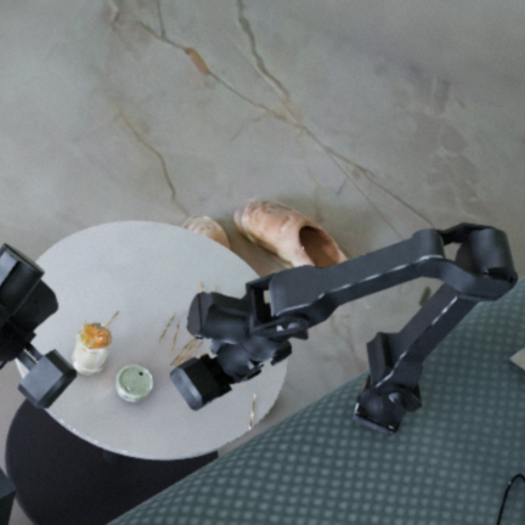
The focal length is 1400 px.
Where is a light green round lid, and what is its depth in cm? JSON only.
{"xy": [134, 383], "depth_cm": 193.6}
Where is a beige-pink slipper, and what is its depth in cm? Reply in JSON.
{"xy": [265, 226], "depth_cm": 266.6}
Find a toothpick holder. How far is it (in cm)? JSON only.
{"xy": [95, 362], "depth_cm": 191.9}
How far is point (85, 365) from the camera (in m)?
1.923
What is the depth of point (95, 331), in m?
1.915
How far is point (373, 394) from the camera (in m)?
1.959
